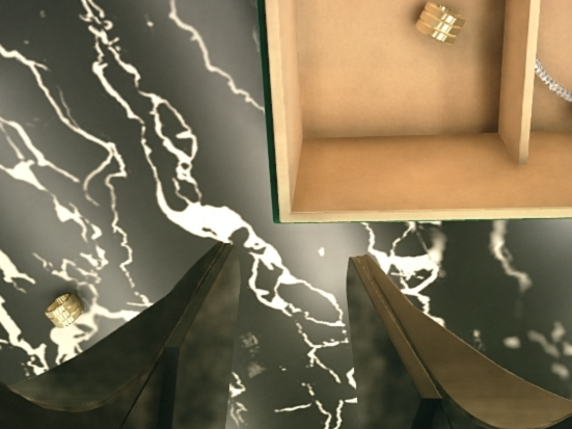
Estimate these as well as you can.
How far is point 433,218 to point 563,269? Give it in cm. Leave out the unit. 10.1
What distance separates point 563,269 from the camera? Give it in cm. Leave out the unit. 25.8
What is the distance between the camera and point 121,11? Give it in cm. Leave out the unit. 22.9
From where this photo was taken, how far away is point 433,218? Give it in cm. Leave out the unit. 18.3
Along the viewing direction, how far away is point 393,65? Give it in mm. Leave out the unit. 225
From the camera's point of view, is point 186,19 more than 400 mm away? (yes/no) no
